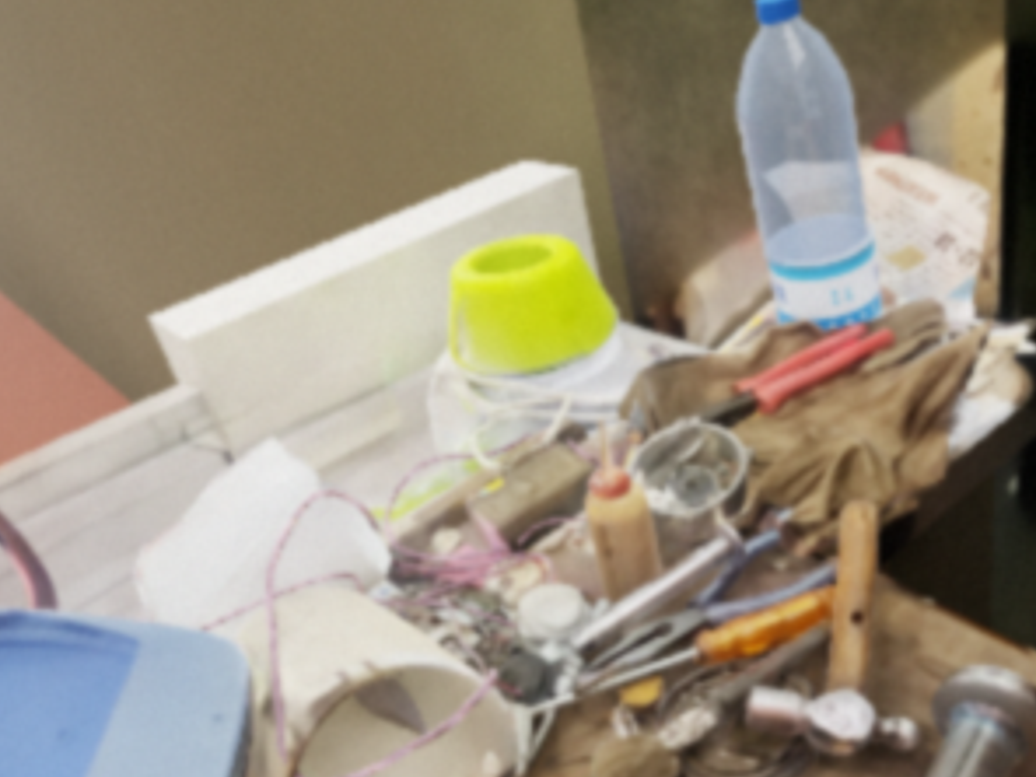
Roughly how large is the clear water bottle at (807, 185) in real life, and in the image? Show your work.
Physical size ≈ 23.3 cm
Edge pixels: (781, 21), (830, 328)
Size in the image = √((830 − 781)² + (328 − 21)²) = 311 px
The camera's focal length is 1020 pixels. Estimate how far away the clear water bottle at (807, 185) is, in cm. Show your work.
Distance from the camera = focal length × physical size / size in the image = 1020 × 23.3 / 311 = 76.4 cm
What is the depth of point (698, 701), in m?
0.562
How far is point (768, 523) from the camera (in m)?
0.670
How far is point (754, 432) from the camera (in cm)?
73.6
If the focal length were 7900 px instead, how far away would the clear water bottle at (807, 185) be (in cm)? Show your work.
Distance from the camera = focal length × physical size / size in the image = 7900 × 23.3 / 311 = 591.9 cm
